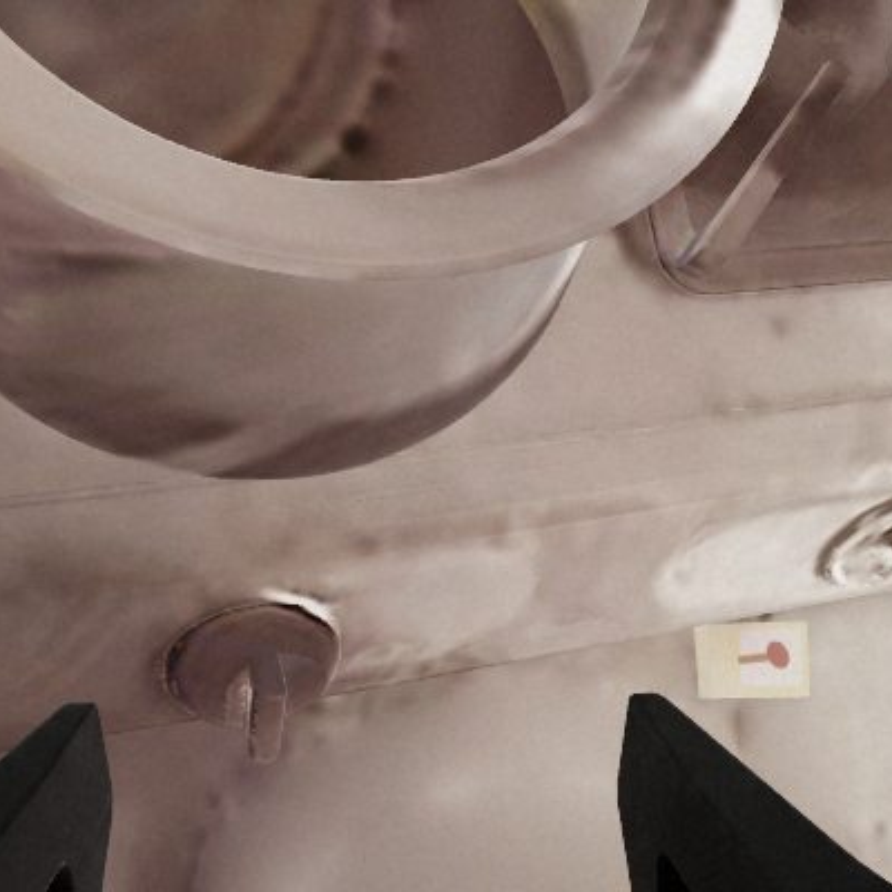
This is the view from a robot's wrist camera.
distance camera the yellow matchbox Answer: About 456 mm.
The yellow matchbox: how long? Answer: About 49 mm.
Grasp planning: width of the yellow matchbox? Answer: About 31 mm.
